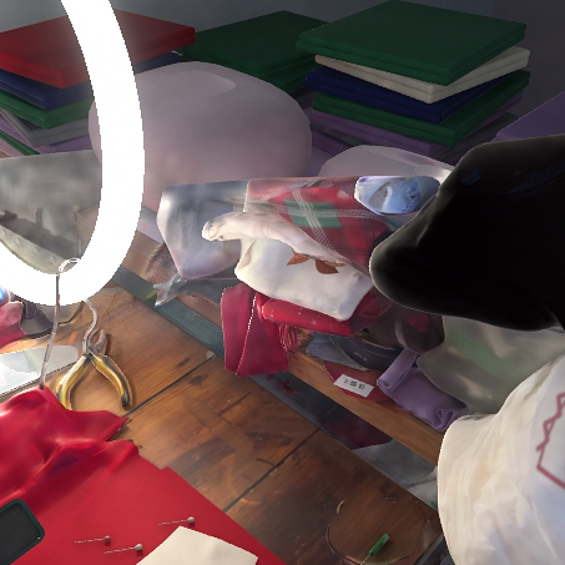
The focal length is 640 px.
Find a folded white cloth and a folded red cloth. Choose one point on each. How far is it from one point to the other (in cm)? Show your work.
Folded white cloth: pixel (293, 267), depth ~ 71.2 cm
Folded red cloth: pixel (262, 341), depth ~ 78.1 cm
Gap in the image plane ~ 9.5 cm
Depth gap = 78.1 - 71.2 = 6.9 cm
Total distance = sqrt(gap in the image plane**2 + depth gap**2) = sqrt(9.5**2 + 6.9**2) = 11.7 cm
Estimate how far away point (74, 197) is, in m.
1.021
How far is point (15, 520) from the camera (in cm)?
57.6
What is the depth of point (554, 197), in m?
0.534
